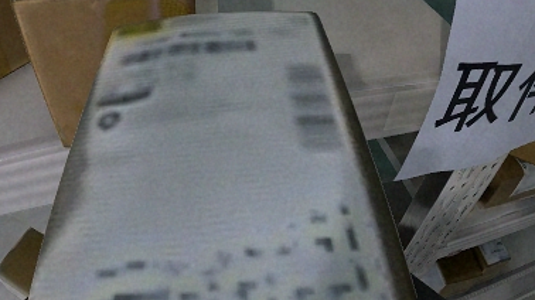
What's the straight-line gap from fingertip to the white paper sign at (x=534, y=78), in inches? 14.6 inches.
